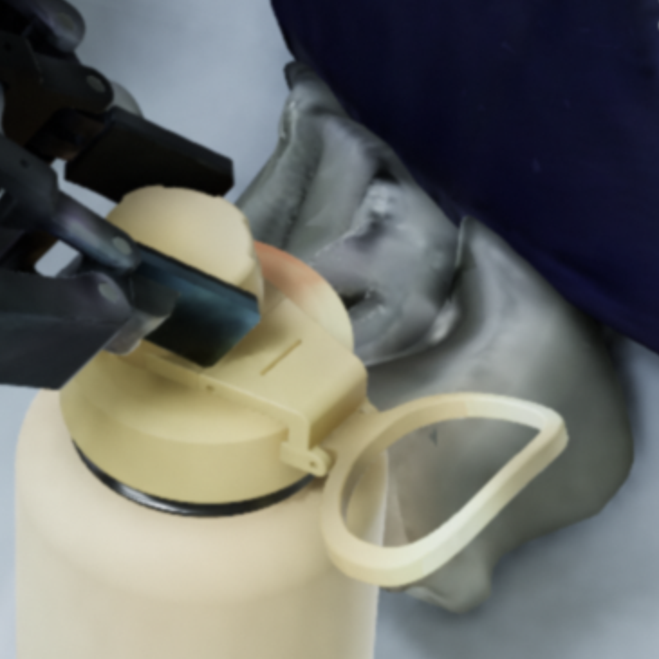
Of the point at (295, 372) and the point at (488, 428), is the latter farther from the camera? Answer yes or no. yes
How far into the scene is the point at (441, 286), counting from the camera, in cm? 136.9 cm
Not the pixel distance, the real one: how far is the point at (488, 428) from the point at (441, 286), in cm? 6.7 cm
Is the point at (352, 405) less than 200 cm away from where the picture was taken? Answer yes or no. yes
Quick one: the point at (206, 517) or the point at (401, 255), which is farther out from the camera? the point at (401, 255)
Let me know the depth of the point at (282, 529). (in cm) 108.6 cm
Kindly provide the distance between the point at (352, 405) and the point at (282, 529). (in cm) 3.6 cm
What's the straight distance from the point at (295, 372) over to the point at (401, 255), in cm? 30.2 cm
